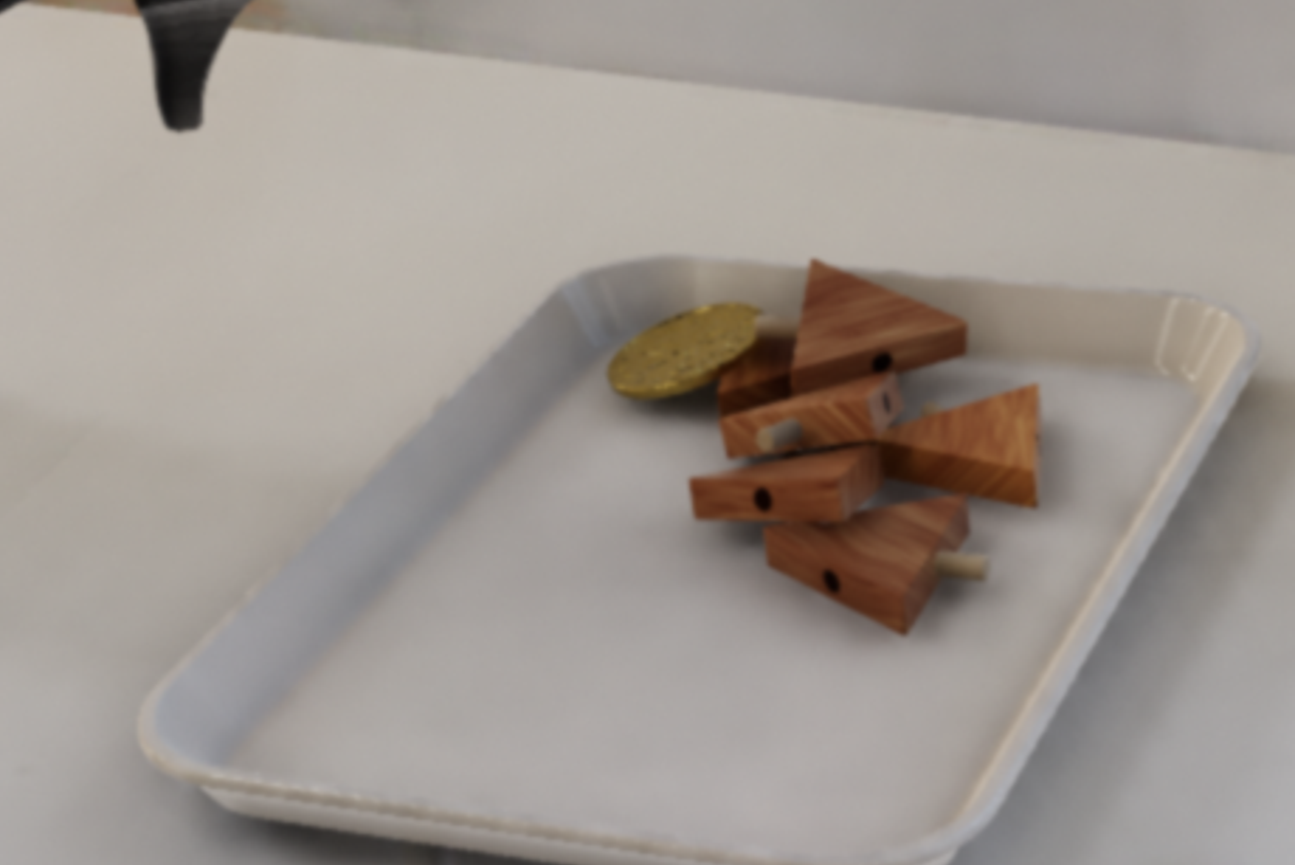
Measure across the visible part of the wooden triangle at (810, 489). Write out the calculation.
True span ~ 4.2 cm
Endpoints: (692, 512), (883, 476)
Span in the image = sqrt((883 - 692)**2 + (512 - 476)**2) = 194 px
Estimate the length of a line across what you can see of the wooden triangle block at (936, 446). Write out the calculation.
True span ~ 3.6 cm
Endpoints: (879, 446), (1041, 446)
Span in the image = 1041 - 879 = 162 px
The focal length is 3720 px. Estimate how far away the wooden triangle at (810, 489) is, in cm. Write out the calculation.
Depth = focal length * true span / span in the image = 3720 * 4.2 / 194 = 80.5 cm
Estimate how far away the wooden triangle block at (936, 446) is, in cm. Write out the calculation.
Depth = focal length * true span / span in the image = 3720 * 3.6 / 162 = 82.7 cm
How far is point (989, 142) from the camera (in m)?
0.989
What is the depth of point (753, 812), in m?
0.694
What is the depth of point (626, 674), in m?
0.747
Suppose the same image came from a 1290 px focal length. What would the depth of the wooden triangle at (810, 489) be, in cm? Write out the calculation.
Depth = focal length * true span / span in the image = 1290 * 4.2 / 194 = 27.9 cm
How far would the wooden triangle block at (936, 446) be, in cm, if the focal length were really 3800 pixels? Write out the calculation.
Depth = focal length * true span / span in the image = 3800 * 3.6 / 162 = 84.4 cm
